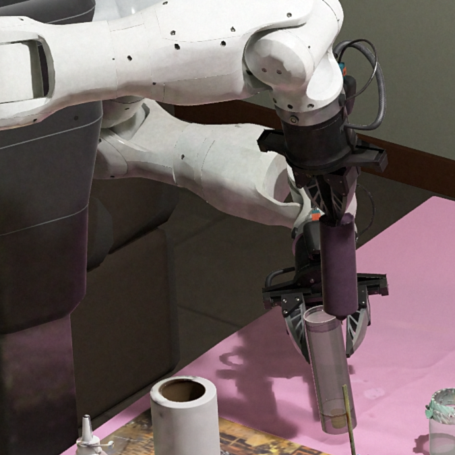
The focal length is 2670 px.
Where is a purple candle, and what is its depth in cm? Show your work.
Location: (344, 265)
Endpoints: (321, 269), (356, 268)
Size in the image = √((356 - 321)² + (269 - 268)²) = 35 px
Real size ≈ 3.9 cm
Distance from the camera = focal length × real size / size in the image = 2670 × 3.9 / 35 = 297.5 cm
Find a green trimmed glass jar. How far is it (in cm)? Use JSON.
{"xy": [453, 443], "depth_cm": 306.7}
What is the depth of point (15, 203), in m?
3.06
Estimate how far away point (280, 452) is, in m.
3.12
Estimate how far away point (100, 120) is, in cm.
308.7
